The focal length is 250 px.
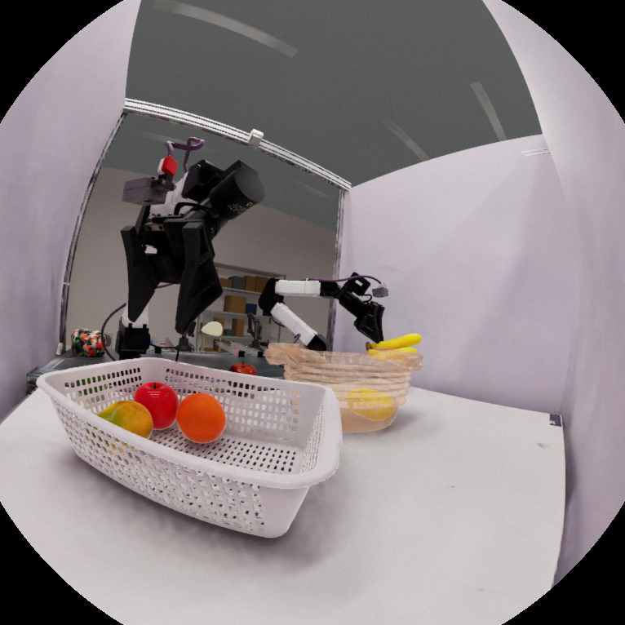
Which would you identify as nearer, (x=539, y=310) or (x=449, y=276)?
(x=539, y=310)

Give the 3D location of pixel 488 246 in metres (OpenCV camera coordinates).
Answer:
(0.627, -0.237, 0.724)

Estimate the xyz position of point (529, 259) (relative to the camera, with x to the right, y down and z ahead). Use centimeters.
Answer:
(71.6, -17.4, 60.3)

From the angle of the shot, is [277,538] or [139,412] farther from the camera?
[139,412]

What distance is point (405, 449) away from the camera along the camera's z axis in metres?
0.37

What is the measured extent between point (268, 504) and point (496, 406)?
28.69 inches

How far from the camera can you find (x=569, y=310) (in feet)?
1.58

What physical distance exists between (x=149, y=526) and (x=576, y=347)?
1002 mm

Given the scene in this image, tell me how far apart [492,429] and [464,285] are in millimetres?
542

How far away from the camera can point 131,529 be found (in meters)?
0.12

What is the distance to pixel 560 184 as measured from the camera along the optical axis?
480 mm

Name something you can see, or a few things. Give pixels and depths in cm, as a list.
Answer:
- flowered pouch (80,337): 59.6 cm
- white plastic basket (322,446): 18.0 cm
- orange fruit (201,427): 29.7 cm
- translucent peach container (365,387): 42.2 cm

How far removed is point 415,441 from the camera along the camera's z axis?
15.60 inches

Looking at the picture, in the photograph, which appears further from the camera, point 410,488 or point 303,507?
point 410,488

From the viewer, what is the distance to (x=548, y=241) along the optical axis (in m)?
0.54

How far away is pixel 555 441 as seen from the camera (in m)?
0.29

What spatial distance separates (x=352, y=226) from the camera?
1.28 m

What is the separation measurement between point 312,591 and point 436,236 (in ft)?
3.51
